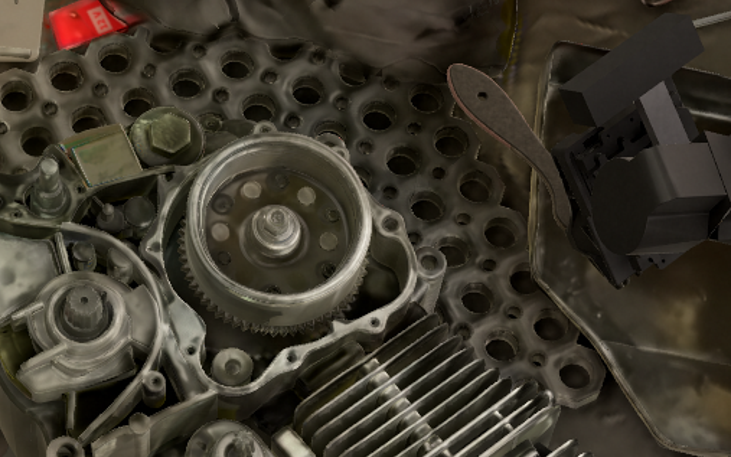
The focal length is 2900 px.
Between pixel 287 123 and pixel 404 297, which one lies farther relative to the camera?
pixel 287 123

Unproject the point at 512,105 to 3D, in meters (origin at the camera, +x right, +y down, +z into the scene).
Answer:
(0.098, -0.082, 1.933)

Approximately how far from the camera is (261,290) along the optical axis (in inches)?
66.98

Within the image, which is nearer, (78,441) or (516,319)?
(78,441)

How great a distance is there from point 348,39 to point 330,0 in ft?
0.098

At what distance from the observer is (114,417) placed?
1686mm

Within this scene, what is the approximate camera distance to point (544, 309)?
1.976 metres

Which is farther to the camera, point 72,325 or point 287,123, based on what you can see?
point 287,123

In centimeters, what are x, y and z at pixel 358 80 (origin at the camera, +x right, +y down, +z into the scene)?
(-0.5, -10.5, 205.0)

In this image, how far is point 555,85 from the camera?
204.1 cm

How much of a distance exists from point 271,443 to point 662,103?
0.313 meters

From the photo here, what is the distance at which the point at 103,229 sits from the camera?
5.654 ft

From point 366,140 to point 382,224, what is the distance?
0.284 metres

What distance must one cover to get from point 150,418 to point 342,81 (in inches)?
16.99

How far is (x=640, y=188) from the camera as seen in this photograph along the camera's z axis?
1670 mm

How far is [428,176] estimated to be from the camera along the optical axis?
6.593 ft

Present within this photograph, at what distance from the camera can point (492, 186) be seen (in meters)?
2.012

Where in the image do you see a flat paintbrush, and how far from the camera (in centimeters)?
[462,77], 193.9 centimeters
